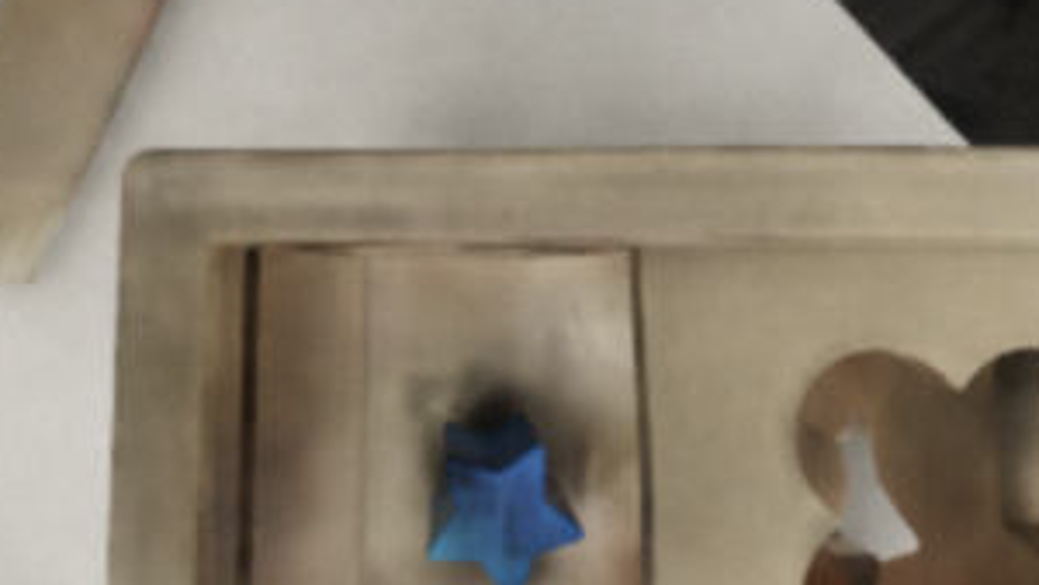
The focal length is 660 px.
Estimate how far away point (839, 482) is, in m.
0.17
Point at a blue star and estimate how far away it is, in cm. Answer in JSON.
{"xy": [496, 503], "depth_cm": 15.7}
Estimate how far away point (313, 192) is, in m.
0.06
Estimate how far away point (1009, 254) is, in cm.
7.6
